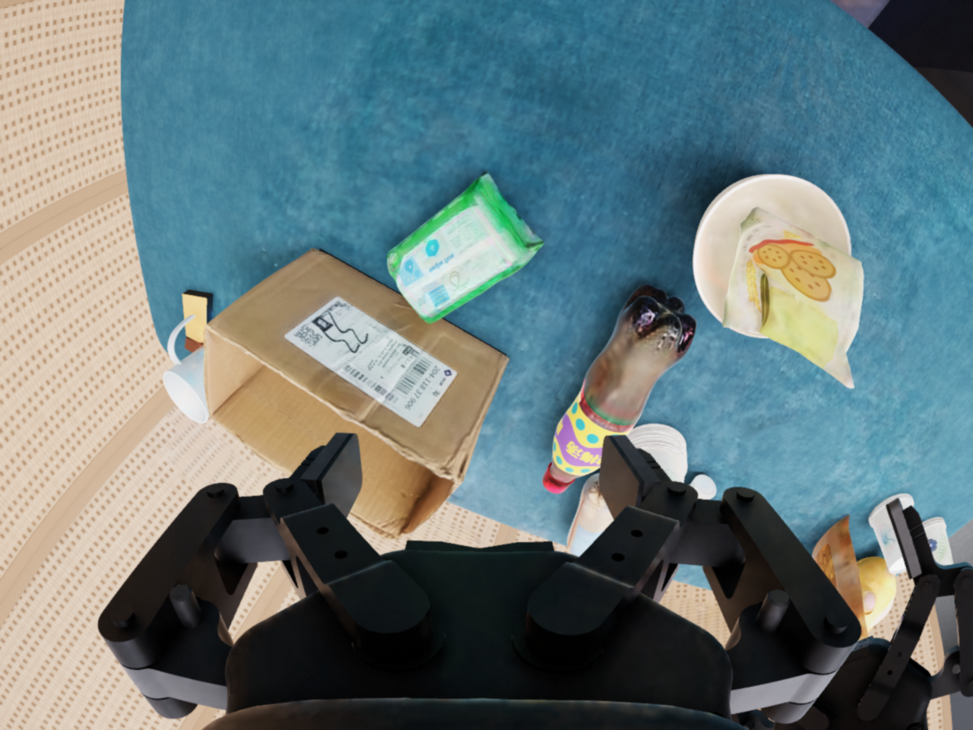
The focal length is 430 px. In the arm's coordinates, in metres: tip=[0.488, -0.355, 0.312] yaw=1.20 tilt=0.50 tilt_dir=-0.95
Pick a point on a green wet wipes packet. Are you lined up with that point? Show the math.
Green wet wipes packet: pixel (457, 244)
Spot straight below the gripper: (568, 230)
Offset right in the picture: about -0.082 m
Offset up in the picture: about -0.010 m
Picture right, in the arm's axes = (cos(yaw), sin(yaw)) = (cos(1.20), sin(1.20)) = (0.362, 0.932)
Picture up, in the arm's axes = (-sin(yaw), cos(yaw)) = (-0.932, 0.362)
Move = offset right * picture right + offset up * picture up = -0.082 * (0.362, 0.932) + (-0.010) * (-0.932, 0.362) = (-0.020, -0.080) m
Goal = tip + move = (0.488, -0.355) + (-0.020, -0.080) = (0.468, -0.435) m
Length of the move = sqrt((-0.020)^2 + (-0.080)^2) = 0.082 m
Lined up (within 0.02 m)? 0.082 >= 0.02, so no
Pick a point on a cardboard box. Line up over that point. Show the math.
Cardboard box: pixel (281, 334)
Spot straight below the gripper: (568, 230)
Offset right in the picture: about -0.207 m
Offset up in the picture: about -0.064 m
Picture right, in the arm's axes = (cos(yaw), sin(yaw)) = (cos(1.20), sin(1.20)) = (0.362, 0.932)
Picture up, in the arm's axes = (-sin(yaw), cos(yaw)) = (-0.932, 0.362)
Move = offset right * picture right + offset up * picture up = -0.207 * (0.362, 0.932) + (-0.064) * (-0.932, 0.362) = (-0.015, -0.216) m
Goal = tip + move = (0.488, -0.355) + (-0.015, -0.216) = (0.473, -0.571) m
Length of the move = sqrt((-0.015)^2 + (-0.216)^2) = 0.217 m
Lined up before the move (within 0.02 m)? 0.217 >= 0.02, so no
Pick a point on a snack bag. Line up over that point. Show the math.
Snack bag: pixel (809, 290)
Spot straight below the gripper: (568, 230)
Offset right in the picture: about 0.172 m
Offset up in the picture: about 0.023 m (measured in the arm's xy plane; from this camera angle, the point appears below the landing spot)
Picture right, in the arm's axes = (cos(yaw), sin(yaw)) = (cos(1.20), sin(1.20)) = (0.362, 0.932)
Picture up, in the arm's axes = (-sin(yaw), cos(yaw)) = (-0.932, 0.362)
Move = offset right * picture right + offset up * picture up = 0.172 * (0.362, 0.932) + 0.023 * (-0.932, 0.362) = (0.041, 0.169) m
Goal = tip + move = (0.488, -0.355) + (0.041, 0.169) = (0.529, -0.186) m
Length of the move = sqrt(0.041^2 + 0.169^2) = 0.174 m
Lined up before the move (within 0.02 m)? 0.174 >= 0.02, so no
